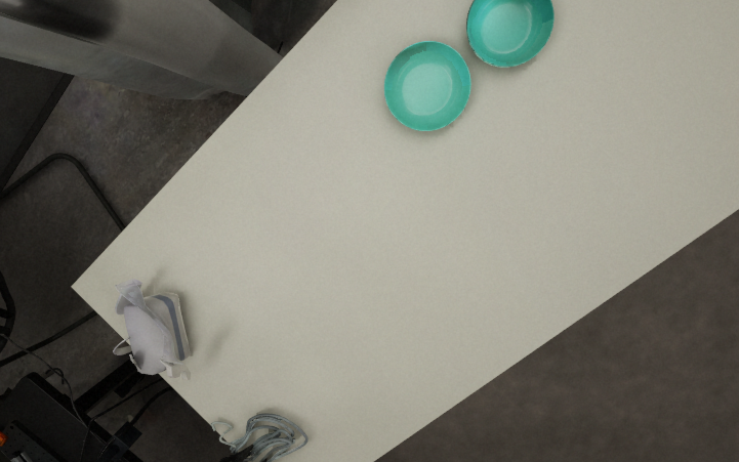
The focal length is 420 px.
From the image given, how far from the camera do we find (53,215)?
5.723ft

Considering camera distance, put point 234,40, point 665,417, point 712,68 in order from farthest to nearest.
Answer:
point 665,417
point 234,40
point 712,68

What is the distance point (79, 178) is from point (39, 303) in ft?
2.041

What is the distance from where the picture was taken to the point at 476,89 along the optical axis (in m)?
0.769

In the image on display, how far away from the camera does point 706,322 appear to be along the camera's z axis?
155.0 centimetres

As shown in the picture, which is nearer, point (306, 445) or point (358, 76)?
point (358, 76)

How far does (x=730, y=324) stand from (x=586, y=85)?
134.9 cm

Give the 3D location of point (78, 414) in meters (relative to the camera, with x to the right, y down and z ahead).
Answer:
(-0.712, 0.448, 1.028)

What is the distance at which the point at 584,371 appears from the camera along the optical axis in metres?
1.643

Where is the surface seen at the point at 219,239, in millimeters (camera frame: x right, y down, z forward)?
(-315, 17, 889)

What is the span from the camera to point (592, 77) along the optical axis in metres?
0.744

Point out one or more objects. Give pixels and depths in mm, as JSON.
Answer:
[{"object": "coiled grey cable", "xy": [269, 417], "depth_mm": 940}, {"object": "teal bowl", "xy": [516, 17], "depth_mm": 733}]

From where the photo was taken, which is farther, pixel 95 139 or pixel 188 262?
pixel 95 139

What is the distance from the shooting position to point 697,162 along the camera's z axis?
0.757 metres

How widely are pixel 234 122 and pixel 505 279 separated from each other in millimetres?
619

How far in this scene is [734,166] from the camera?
29.60 inches

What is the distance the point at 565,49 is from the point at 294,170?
0.535 meters

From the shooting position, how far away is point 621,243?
802 mm
